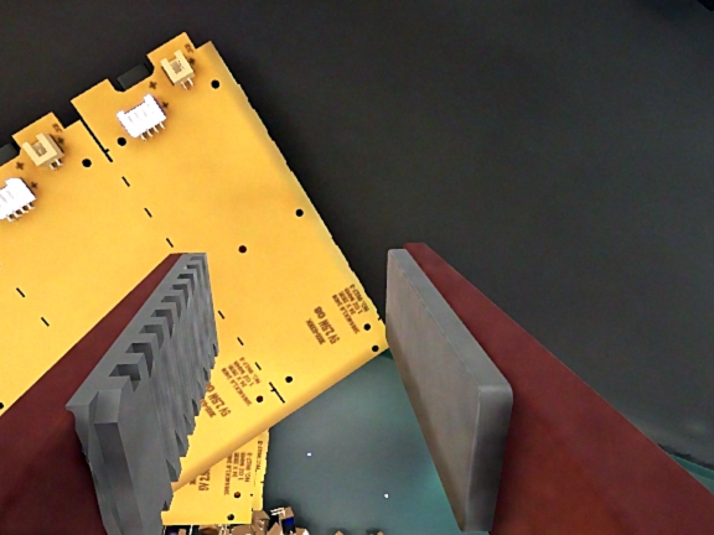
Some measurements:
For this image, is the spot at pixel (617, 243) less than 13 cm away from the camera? No
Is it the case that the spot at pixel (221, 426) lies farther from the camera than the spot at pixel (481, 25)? No
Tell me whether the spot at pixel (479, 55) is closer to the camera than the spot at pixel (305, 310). No
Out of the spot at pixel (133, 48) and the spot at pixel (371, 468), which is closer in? The spot at pixel (133, 48)
